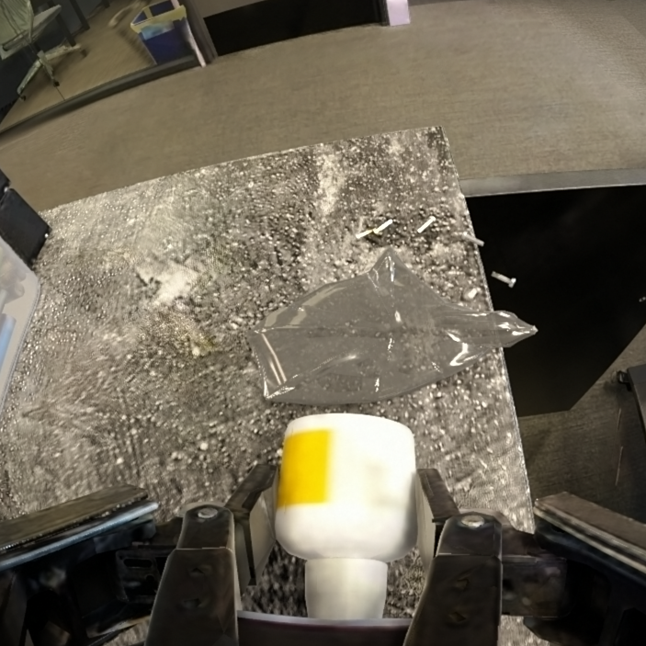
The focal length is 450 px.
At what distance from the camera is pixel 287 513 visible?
120 mm

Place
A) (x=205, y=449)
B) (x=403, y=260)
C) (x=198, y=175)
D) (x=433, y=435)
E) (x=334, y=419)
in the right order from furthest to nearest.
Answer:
(x=198, y=175), (x=403, y=260), (x=205, y=449), (x=433, y=435), (x=334, y=419)

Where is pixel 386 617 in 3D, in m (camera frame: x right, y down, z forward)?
(0.024, 0.133, 0.172)

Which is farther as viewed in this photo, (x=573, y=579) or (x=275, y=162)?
(x=275, y=162)

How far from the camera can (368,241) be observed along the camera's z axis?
0.264 meters

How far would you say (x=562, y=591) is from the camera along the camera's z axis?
73 mm

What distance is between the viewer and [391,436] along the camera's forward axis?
0.133 meters

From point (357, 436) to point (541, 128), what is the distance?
1.647 metres

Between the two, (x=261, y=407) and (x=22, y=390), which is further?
(x=22, y=390)

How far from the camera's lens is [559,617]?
0.074 m

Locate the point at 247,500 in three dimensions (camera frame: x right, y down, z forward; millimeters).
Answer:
(-19, 44, 106)

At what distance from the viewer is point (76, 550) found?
0.072 metres

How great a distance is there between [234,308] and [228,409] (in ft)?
0.202

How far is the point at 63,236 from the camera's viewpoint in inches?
13.37

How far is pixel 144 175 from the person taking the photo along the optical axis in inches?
68.51

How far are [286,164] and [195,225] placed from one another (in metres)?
0.079

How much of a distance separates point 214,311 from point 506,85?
1765mm
